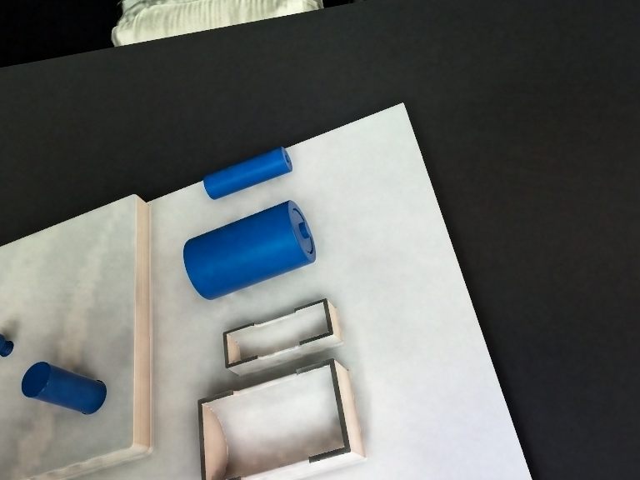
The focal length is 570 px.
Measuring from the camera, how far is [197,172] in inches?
14.32

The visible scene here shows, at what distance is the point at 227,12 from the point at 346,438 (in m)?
1.007

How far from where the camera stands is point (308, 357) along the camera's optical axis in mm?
268

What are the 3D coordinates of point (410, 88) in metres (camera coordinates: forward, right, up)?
(0.331, 0.053, 0.089)

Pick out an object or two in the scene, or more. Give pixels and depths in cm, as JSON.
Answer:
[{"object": "thin blue rod", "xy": [245, 173], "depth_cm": 32.0}, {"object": "large blue cylinder", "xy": [238, 253], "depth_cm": 27.3}]

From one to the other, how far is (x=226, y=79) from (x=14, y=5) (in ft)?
2.982

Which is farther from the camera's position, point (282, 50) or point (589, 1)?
point (282, 50)

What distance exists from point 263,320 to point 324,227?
57 mm

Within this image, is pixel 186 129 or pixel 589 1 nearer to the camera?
pixel 589 1

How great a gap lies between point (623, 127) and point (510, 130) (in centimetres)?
5.4

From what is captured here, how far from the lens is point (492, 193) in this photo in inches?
11.01

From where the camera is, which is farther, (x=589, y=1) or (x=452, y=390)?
(x=589, y=1)

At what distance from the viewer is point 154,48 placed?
44.5 cm

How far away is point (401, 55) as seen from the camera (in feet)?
1.137

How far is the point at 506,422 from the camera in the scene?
223 mm

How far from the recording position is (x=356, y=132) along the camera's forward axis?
323 mm

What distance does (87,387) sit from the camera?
10.84 inches

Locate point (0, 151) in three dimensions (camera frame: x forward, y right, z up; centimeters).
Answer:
(45.5, -24.9, 6.9)
